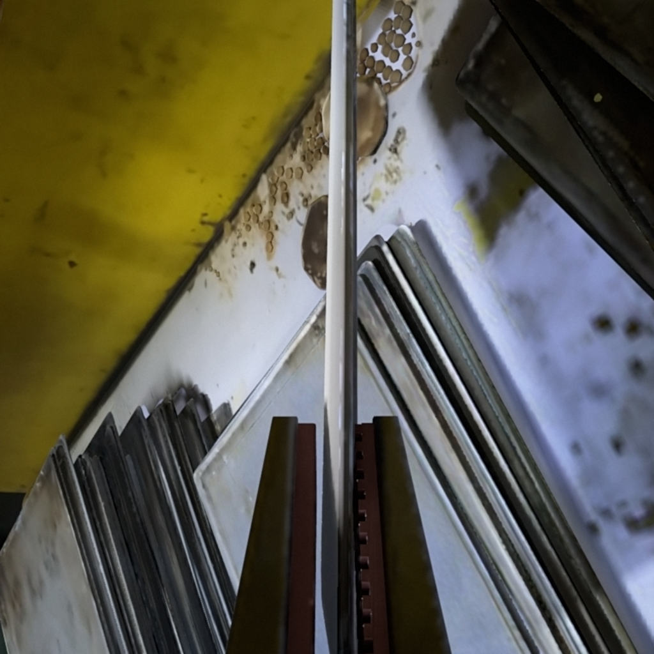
**In this photo, does the baking tray seen at (341, 248) lie less than 250 mm from the point the shot was taken from?**
Yes

**Quick check: how far is the spot at pixel (476, 432) from the baking tray seen at (341, 248)?**
438 mm

**In this image, which is closer: the spot at pixel (611, 129) or the spot at pixel (476, 432)?**
The spot at pixel (611, 129)

**Is the spot at pixel (48, 578) nearer to the camera than the spot at pixel (510, 89), or the other way round?**
The spot at pixel (510, 89)

**which one closer to camera, the spot at pixel (328, 629) or the spot at pixel (424, 289)?**
The spot at pixel (328, 629)

